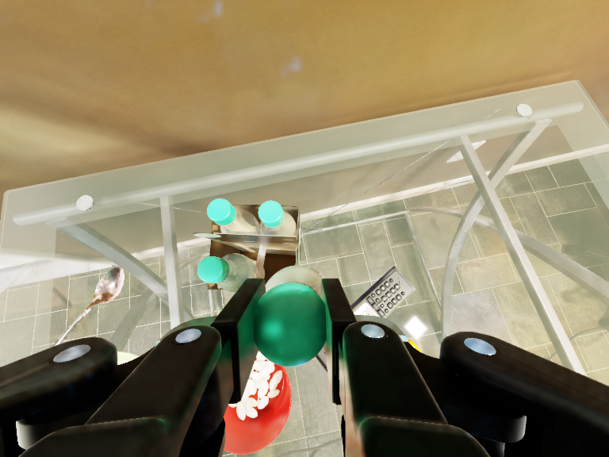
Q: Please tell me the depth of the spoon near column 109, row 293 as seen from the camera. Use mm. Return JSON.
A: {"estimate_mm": 357}
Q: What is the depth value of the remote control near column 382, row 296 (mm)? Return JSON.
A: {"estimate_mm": 332}
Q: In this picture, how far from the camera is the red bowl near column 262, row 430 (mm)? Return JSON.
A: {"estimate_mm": 289}
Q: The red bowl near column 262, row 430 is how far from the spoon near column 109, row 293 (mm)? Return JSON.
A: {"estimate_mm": 330}
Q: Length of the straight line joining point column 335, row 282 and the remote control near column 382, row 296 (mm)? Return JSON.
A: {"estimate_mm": 288}
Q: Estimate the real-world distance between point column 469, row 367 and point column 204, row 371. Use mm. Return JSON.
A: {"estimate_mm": 44}
